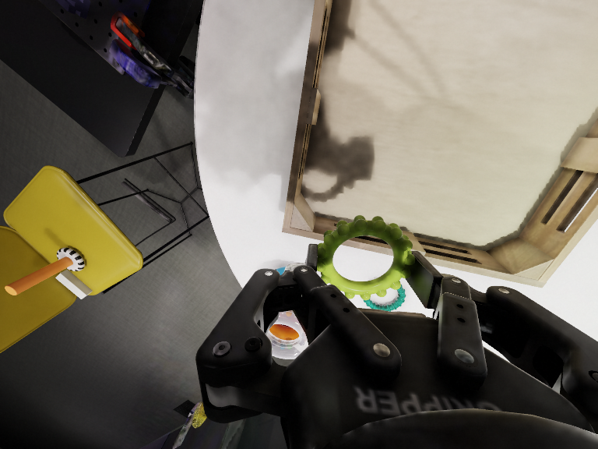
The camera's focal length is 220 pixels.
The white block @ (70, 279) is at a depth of 90 cm.
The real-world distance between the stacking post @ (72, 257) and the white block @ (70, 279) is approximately 14 cm.
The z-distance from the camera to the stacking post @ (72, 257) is 84 cm.
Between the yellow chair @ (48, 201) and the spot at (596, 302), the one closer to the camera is the spot at (596, 302).
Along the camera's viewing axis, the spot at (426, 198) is 27 cm out.
